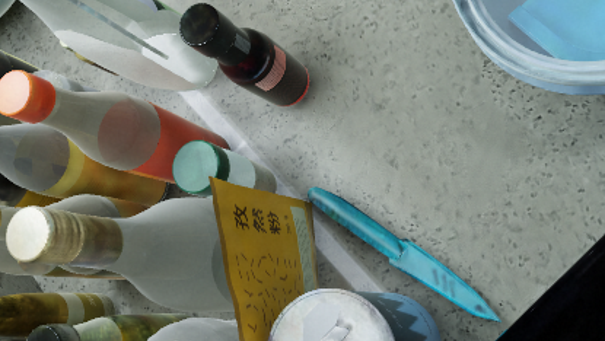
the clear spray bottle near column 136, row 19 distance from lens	56.9 centimetres
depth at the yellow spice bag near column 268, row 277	51.1 centimetres
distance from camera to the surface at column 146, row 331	56.5 centimetres
